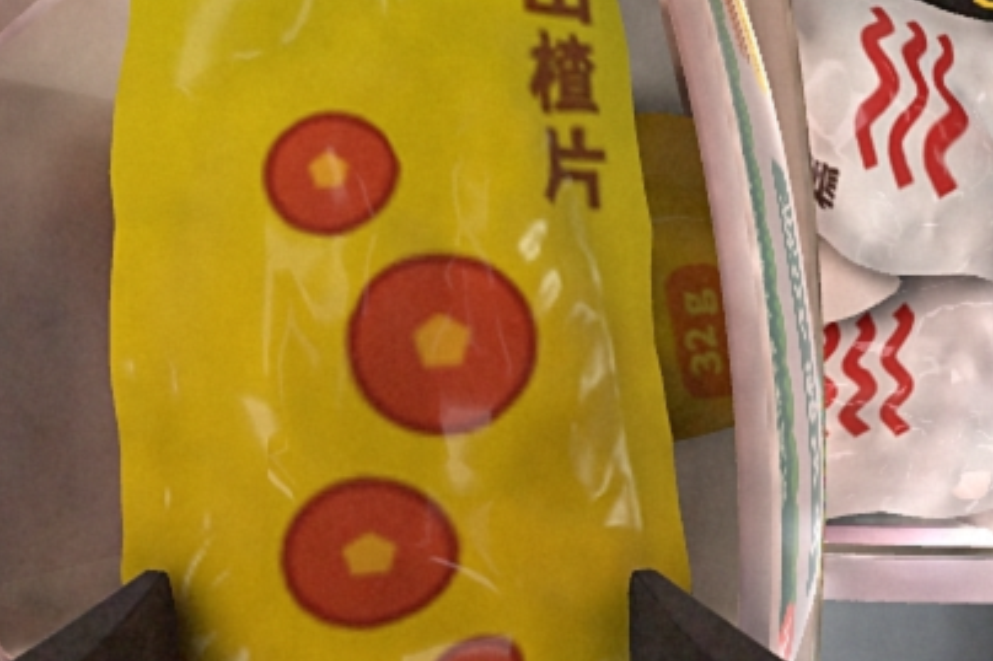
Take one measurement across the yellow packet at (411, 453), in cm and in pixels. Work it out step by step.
True span ≈ 7.5 cm
Opposite edges: (120, 468), (673, 440)
Span in pixels = √((673 − 120)² + (468 − 440)²) = 554 px
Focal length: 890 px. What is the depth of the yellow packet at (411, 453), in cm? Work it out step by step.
Distance = focal length × true span / span in pixels = 890 × 7.5 / 554 = 12.0 cm
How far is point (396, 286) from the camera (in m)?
0.114
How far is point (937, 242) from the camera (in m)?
0.272
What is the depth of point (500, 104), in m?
0.124
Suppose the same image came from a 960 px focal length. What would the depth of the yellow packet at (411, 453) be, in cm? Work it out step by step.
Distance = focal length × true span / span in pixels = 960 × 7.5 / 554 = 13.0 cm
